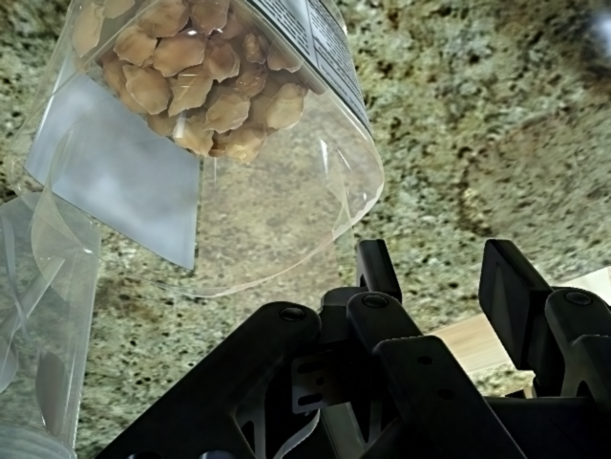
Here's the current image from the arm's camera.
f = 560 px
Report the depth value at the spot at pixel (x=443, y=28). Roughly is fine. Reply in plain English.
Estimated at 32 cm.
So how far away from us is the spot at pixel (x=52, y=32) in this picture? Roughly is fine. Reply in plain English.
Estimated at 30 cm.
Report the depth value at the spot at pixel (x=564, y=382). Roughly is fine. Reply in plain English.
The camera is 11 cm from the spot at pixel (x=564, y=382).
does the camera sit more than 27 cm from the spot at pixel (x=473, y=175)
Yes.
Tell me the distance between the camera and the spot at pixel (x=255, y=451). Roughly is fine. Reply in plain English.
About 10 cm from the camera.
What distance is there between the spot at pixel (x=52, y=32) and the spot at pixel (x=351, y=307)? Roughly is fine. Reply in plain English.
About 26 cm.
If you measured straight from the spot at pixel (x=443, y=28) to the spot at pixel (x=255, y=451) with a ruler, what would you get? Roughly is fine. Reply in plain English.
I'd say 28 cm.
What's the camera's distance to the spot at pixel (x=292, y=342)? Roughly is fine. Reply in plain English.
11 cm.
